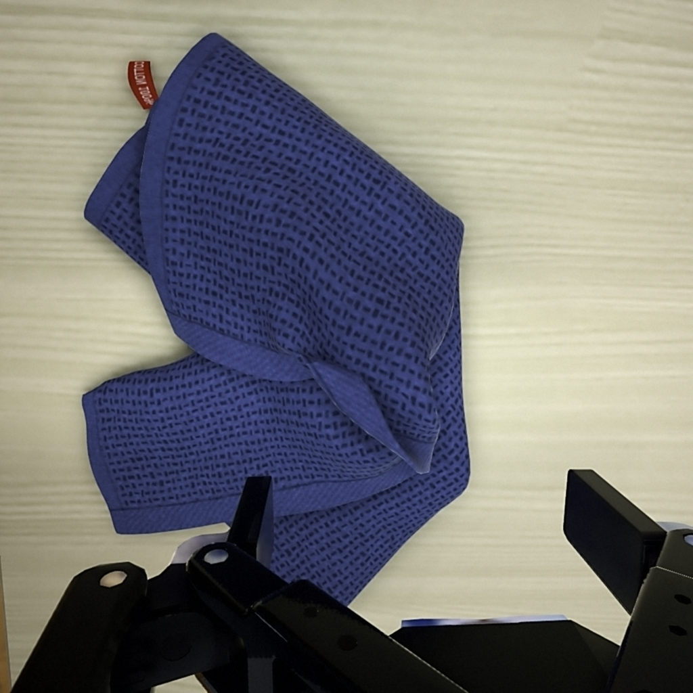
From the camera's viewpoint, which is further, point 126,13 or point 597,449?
point 597,449

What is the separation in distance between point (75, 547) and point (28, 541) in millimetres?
24

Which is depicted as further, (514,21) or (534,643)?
(514,21)

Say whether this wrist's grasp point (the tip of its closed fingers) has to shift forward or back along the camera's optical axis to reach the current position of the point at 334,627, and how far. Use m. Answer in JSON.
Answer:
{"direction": "back", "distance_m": 0.087}

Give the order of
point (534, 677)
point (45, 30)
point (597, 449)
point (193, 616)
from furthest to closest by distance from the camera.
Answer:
point (597, 449) → point (45, 30) → point (193, 616) → point (534, 677)

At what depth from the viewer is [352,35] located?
0.237 m

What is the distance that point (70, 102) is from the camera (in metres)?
0.237

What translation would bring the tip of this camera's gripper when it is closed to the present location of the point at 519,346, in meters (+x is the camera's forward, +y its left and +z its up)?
(0.102, -0.067, 0.043)

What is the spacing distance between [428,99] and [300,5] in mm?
70

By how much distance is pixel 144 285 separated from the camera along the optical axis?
0.255 m

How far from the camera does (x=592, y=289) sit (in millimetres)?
265

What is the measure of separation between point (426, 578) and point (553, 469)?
93 millimetres

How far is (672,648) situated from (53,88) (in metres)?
0.286

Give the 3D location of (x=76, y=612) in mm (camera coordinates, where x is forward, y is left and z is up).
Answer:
(89, 46, -45)

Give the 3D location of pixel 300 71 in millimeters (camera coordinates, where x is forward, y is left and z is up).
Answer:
(239, 21, 124)

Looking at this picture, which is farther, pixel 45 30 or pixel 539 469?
pixel 539 469

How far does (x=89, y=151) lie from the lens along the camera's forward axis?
24.2 centimetres

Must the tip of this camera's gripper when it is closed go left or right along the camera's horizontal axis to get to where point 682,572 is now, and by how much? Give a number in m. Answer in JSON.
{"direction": "right", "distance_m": 0.042}

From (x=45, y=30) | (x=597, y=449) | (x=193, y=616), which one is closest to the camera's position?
(x=193, y=616)

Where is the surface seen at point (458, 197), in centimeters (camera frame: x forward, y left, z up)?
(25.3, -5.4, 7.1)

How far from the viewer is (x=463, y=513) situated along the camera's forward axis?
28.6cm

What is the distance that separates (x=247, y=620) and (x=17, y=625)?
0.278m

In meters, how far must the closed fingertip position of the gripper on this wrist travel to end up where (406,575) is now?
0.150

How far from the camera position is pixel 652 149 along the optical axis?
25.3 centimetres

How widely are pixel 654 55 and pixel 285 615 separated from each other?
28.3 cm

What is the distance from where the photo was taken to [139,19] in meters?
0.232

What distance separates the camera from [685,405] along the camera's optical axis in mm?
280
